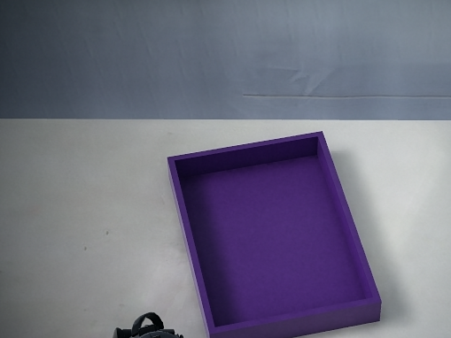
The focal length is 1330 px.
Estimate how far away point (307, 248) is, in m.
1.62
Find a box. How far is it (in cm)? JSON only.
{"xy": [253, 233], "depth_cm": 163.6}
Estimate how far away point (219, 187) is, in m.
1.68
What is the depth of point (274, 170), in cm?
170.3
